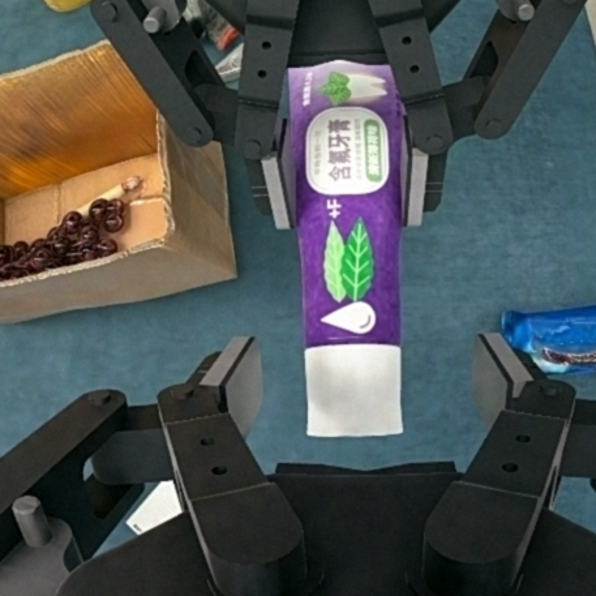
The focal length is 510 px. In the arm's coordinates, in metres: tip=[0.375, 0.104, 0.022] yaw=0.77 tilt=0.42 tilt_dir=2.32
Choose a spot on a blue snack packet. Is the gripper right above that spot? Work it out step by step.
Blue snack packet: pixel (594, 347)
Spot straight below the gripper: (366, 367)
Error right in the image ≈ 0.170 m
Error up in the image ≈ 0.007 m
Image right, in the arm's axes = (cos(yaw), sin(yaw)) = (cos(0.77), sin(0.77)) = (0.718, 0.696)
Image up, in the arm's axes = (-sin(yaw), cos(yaw)) = (-0.696, 0.718)
Move = error right × image right + error up × image up = 0.170 × (0.718, 0.696) + 0.007 × (-0.696, 0.718) = (0.117, 0.123) m
Target = tip + move = (0.375, 0.104) + (0.117, 0.123) = (0.492, 0.227) m
Length of the move = √(0.117² + 0.123²) = 0.170 m
Lined up (within 0.02 m)? 0.170 ≥ 0.02, so no
